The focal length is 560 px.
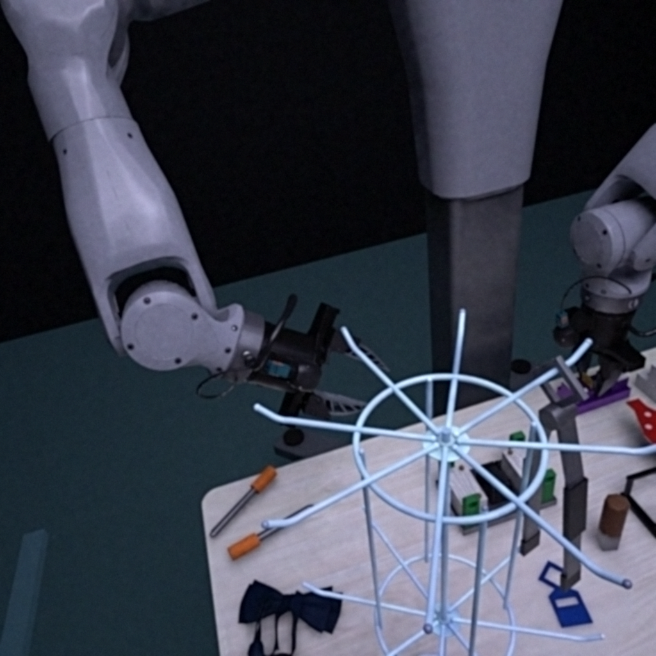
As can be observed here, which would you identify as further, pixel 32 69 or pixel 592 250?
pixel 592 250

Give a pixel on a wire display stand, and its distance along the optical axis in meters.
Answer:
(456,448), 0.296 meters

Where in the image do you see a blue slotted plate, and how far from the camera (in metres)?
(573, 610), 0.601 metres

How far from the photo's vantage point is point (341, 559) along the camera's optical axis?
2.269ft

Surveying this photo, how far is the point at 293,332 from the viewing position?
59.3cm

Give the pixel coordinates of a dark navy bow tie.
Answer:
(328, 607)

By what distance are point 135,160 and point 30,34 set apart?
13.5cm

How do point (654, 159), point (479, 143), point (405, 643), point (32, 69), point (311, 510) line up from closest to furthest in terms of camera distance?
point (311, 510) < point (405, 643) < point (32, 69) < point (654, 159) < point (479, 143)

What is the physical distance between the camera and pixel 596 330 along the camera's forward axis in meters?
0.747

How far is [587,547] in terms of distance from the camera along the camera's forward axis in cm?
66.0

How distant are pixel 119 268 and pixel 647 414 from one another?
689 millimetres

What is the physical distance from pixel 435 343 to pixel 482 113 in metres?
0.428

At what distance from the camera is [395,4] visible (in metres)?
0.684

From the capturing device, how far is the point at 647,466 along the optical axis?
74.0 cm

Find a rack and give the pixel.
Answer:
(646,519)

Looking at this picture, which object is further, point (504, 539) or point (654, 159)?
point (504, 539)

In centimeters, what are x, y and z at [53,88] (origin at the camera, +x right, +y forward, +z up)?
(-24.9, 50.5, 21.8)

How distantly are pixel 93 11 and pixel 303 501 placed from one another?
616 millimetres

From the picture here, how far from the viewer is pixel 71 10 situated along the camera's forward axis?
0.492 m

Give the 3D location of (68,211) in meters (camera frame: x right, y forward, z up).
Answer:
(-0.238, 0.512, 0.107)

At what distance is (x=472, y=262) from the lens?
0.857m
